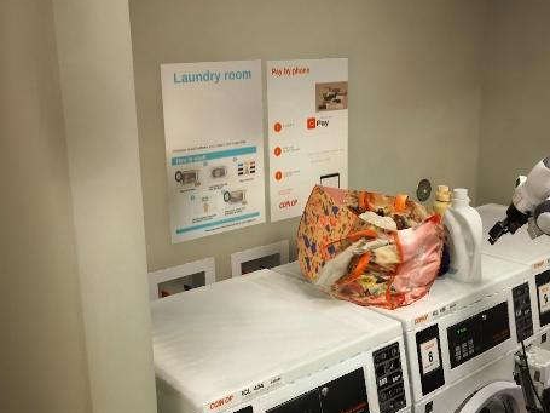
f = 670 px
Roughly how far is the white detergent bottle at (462,245) from the floral shopping bag at (417,241) in the actual scene, in metres? Tell me briefly.
Around 0.28 m.

Roughly how far is the surface at (536,156) from the surface at (93,144) in the actual scene, in metres? Tell me briefly.
Around 2.44 m.

Roughly how far is the beige cloth at (348,257) from the surface at (45,57) in the actual scene, in metres? Tell me briefly.
Around 1.11 m.

